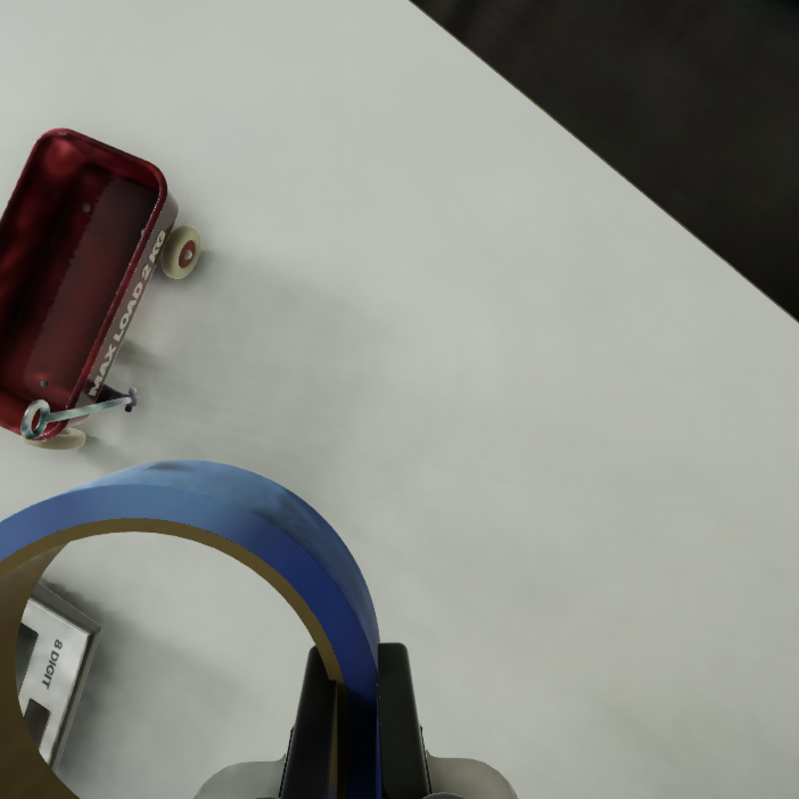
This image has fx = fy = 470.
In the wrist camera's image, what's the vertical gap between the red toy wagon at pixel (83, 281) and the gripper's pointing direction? 10.1cm up.
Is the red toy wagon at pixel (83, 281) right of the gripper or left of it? Left.
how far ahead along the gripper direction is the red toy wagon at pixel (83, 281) 7.3cm.
